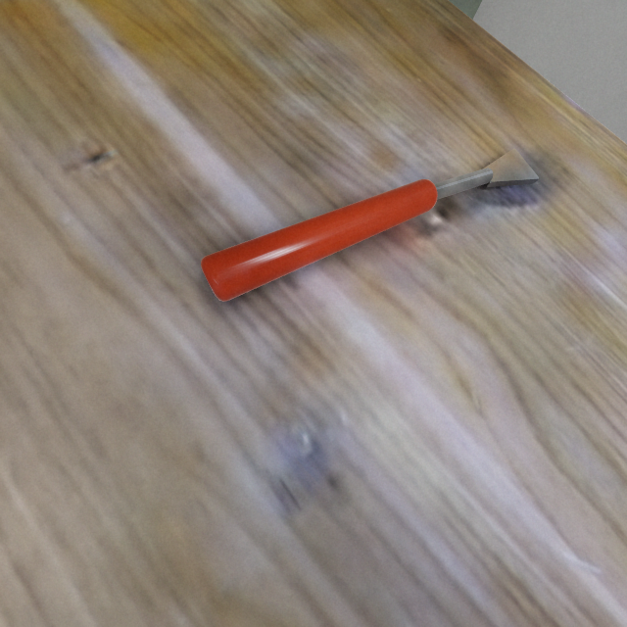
(1) For this image, determine the depth of the spot at pixel (72, 281). I need it in millimetres.
Solution: From the viewpoint of this photo, the spot at pixel (72, 281) is 89 mm away.
(2) What is the depth value of the spot at pixel (32, 483), in millimetres?
Solution: From the look of it, the spot at pixel (32, 483) is 71 mm from the camera.
(3) Which is the more distant of the spot at pixel (186, 510) and the spot at pixel (425, 9)?
Solution: In this photo, of the spot at pixel (186, 510) and the spot at pixel (425, 9), the more distant one is the spot at pixel (425, 9).
(4) Give me the depth of the spot at pixel (79, 533). I need it in millimetres.
Solution: The spot at pixel (79, 533) lies at roughly 70 mm from the camera.
(5) How far would I have to move to get from the spot at pixel (32, 483) to the spot at pixel (363, 412) in a straight line, in millimetres?
Solution: The direct distance between the spot at pixel (32, 483) and the spot at pixel (363, 412) works out to 102 mm.
(6) Let me know the depth of the spot at pixel (363, 412). I need it in millimetres.
Solution: From the lens, the spot at pixel (363, 412) is about 89 mm away.
